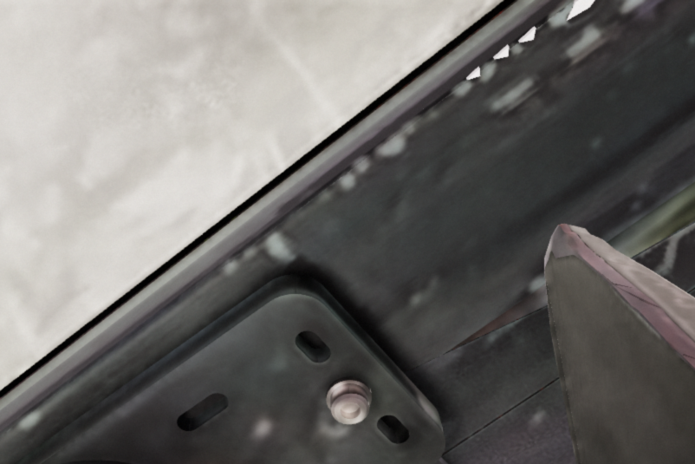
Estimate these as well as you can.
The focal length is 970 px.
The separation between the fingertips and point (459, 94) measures 110 millimetres.
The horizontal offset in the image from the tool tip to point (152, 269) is 39 millimetres left.
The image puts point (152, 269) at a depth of 252 millimetres.
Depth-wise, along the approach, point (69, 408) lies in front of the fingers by 31 millimetres.
